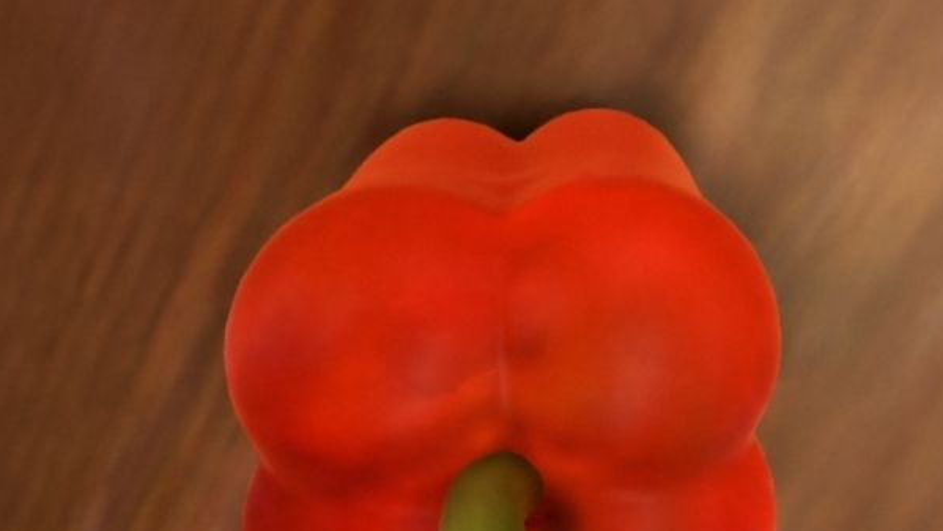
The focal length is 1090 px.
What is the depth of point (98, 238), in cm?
13.7
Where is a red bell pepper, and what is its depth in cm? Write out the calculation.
Pixel: (562, 456)
Edges: (252, 442), (771, 392)
Apparent span = √((771 - 252)² + (442 - 392)²) = 521 px
Actual span ≈ 3.9 cm
Depth = focal length × actual span / apparent span = 1090 × 3.9 / 521 = 8.2 cm
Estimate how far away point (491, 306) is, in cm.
8.0
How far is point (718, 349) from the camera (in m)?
0.081
